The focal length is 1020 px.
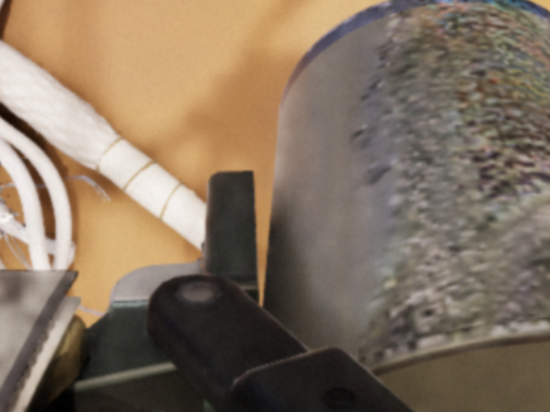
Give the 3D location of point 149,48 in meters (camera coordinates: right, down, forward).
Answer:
(-0.046, -0.057, 0.373)

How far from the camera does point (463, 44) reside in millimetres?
149

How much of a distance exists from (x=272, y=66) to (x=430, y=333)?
25.7cm

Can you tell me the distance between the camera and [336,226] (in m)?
0.133

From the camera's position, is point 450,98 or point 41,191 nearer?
point 450,98

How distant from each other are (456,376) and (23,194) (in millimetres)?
218

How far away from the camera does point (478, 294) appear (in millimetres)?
115

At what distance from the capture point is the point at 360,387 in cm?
9.3

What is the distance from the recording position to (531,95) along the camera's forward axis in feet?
0.463

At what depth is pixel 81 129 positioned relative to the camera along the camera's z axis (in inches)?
14.19

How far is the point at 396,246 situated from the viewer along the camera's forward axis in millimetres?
124

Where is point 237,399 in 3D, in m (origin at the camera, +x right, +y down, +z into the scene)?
(-0.004, 0.019, 0.097)

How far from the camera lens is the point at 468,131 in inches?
5.31

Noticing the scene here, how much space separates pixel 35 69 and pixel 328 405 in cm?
29.9

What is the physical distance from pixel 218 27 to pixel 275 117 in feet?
0.129

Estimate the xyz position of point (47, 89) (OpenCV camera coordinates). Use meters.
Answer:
(-0.081, -0.042, 0.364)

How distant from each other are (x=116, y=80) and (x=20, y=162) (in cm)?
4.7

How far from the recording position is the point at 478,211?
0.407 ft
